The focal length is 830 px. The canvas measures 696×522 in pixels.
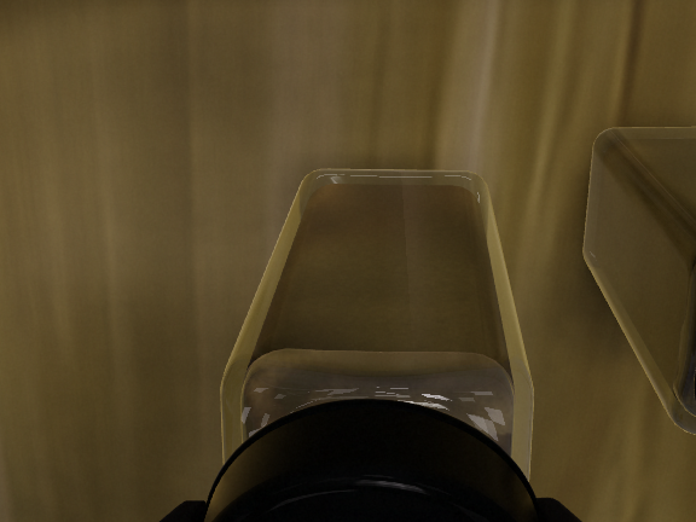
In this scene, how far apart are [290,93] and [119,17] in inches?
1.88

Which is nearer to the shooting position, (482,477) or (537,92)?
(482,477)

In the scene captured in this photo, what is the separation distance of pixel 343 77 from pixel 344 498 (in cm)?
15.3

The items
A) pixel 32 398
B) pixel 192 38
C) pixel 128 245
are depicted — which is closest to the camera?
pixel 192 38

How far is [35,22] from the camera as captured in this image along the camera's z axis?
0.218 m

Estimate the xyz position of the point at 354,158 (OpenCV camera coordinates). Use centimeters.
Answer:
(0.2, -2.8, 23.0)

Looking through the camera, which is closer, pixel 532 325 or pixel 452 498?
pixel 452 498

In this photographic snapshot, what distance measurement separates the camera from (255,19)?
21.6cm

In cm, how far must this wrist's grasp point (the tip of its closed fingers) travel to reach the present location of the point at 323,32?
14.4

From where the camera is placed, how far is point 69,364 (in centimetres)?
26.1

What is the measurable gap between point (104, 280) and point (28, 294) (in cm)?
2.4

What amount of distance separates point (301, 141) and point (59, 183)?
6.9cm

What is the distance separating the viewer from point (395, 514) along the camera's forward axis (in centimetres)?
8.8

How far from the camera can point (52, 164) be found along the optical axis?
9.23 inches

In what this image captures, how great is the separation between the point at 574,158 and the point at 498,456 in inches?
5.77

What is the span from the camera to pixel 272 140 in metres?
0.229

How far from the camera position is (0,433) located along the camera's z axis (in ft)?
0.896

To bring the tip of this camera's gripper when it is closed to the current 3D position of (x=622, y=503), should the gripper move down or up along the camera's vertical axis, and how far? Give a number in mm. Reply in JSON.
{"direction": "down", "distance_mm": 46}

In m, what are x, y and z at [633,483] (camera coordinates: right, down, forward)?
(0.096, 0.075, 0.273)

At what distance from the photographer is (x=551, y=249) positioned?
239mm

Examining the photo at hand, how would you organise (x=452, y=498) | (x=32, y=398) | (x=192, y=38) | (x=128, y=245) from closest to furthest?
1. (x=452, y=498)
2. (x=192, y=38)
3. (x=128, y=245)
4. (x=32, y=398)

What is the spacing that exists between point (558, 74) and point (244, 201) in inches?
3.67

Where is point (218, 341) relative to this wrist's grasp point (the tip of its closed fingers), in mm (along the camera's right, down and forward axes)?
(-43, -12, 146)

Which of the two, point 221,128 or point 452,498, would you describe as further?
point 221,128

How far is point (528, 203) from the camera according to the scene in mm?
233

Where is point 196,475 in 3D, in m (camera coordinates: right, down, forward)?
(-0.050, 0.071, 0.277)

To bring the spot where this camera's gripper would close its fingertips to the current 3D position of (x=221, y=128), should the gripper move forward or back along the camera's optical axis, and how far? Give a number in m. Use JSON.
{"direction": "forward", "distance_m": 0.118}
